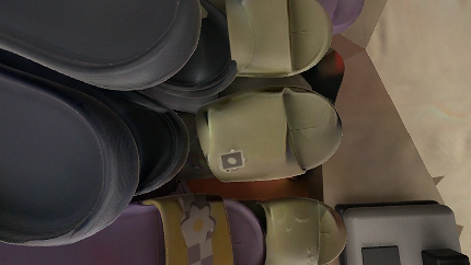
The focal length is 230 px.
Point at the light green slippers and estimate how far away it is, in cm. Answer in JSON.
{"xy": [216, 131], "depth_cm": 21.8}
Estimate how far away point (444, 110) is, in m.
1.288
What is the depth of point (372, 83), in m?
1.289
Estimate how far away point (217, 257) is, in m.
0.215
